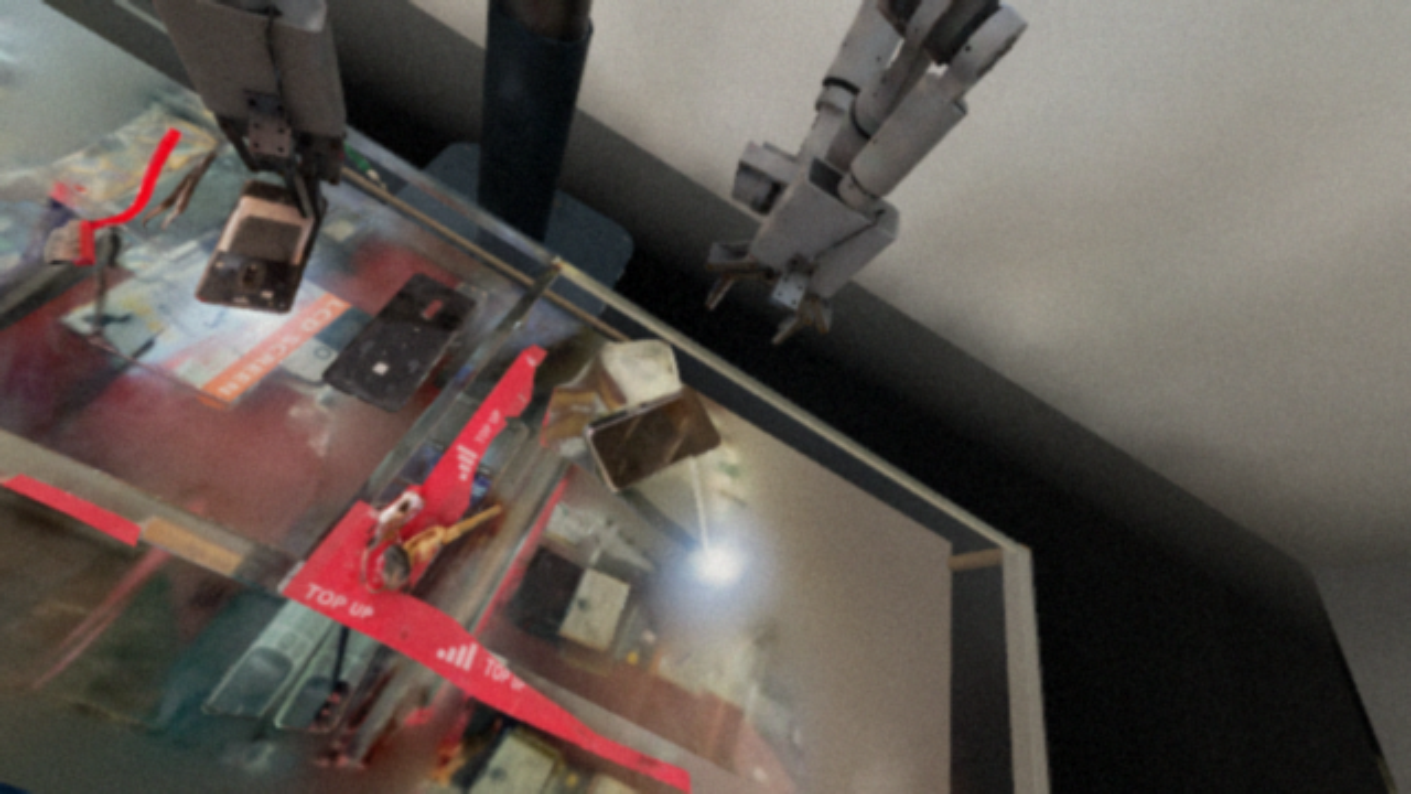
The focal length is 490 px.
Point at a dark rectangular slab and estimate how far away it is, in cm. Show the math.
Pixel: (631, 442)
Endpoints: (637, 404), (665, 469)
Size in the image = √((665 - 637)² + (469 - 404)²) = 71 px
Actual size ≈ 8.7 cm
Depth = focal length · actual size / size in the image = 490 · 8.7 / 71 = 60.0 cm
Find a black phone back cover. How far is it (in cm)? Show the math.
Pixel: (391, 351)
Endpoints: (357, 397), (447, 284)
Size in the image = √((447 - 357)² + (397 - 284)²) = 144 px
Actual size ≈ 16.0 cm
Depth = focal length · actual size / size in the image = 490 · 16.0 / 144 = 54.4 cm
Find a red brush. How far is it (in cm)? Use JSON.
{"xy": [80, 250], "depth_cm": 43.3}
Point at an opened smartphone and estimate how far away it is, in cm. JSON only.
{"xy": [270, 256], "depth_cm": 49.9}
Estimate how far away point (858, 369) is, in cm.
197.6
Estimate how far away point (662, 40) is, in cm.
163.8
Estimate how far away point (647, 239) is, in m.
1.780
